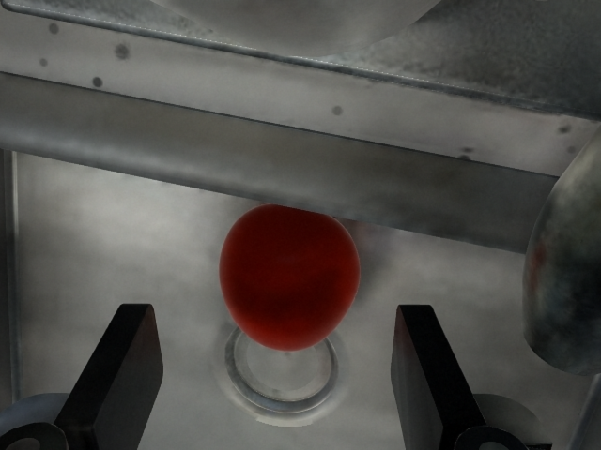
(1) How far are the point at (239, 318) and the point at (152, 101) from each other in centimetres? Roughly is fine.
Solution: about 7 cm
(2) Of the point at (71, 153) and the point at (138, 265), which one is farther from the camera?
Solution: the point at (138, 265)
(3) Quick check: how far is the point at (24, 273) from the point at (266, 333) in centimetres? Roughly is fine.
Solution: about 10 cm
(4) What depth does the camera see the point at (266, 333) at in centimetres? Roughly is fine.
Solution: about 14 cm
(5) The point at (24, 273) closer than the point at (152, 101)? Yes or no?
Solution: no
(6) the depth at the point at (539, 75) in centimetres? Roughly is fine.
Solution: about 7 cm
